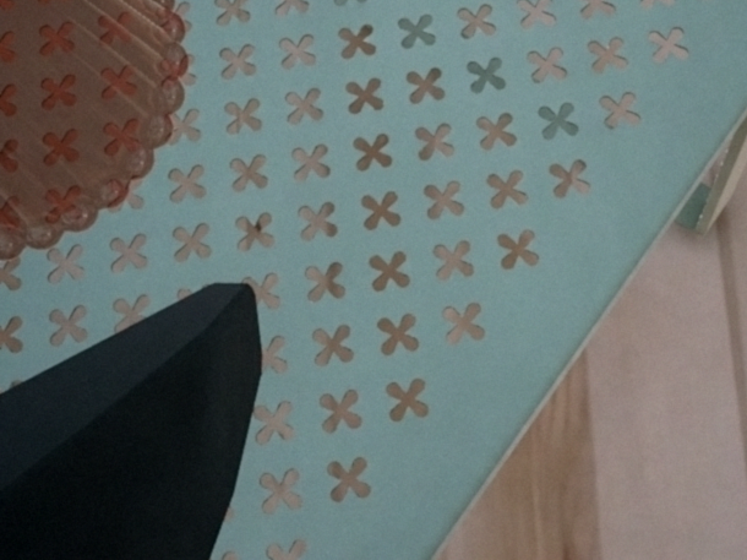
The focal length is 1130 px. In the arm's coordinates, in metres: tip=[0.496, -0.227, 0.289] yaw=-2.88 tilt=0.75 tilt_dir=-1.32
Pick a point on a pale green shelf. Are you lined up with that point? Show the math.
Pale green shelf: at (490, 389)
Spot straight below the gripper: (572, 510)
Gap right in the image: about -0.019 m
Gap up in the image: about 0.008 m
Image right, in the arm's axes = (cos(yaw), sin(yaw)) = (cos(-2.88), sin(-2.88)) = (-0.966, -0.259)
Image up, in the arm's axes = (-sin(yaw), cos(yaw)) = (0.259, -0.966)
Move = gap right * image right + gap up * image up = -0.019 * (-0.966, -0.259) + 0.008 * (0.259, -0.966) = (0.020, -0.003) m
Target = tip + move = (0.496, -0.227) + (0.020, -0.003) = (0.516, -0.230) m
Distance to move = sqrt(0.020^2 + (-0.003)^2) = 0.02022 m
Lined up (within 0.02 m)? 0.02022 >= 0.02, so no
